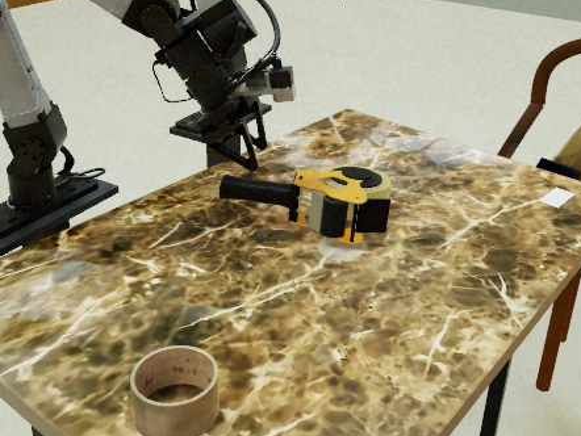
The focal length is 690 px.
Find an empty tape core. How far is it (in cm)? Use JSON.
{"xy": [189, 415], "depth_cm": 65.0}
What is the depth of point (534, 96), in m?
2.044
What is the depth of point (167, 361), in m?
0.714
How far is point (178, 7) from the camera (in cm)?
96.1
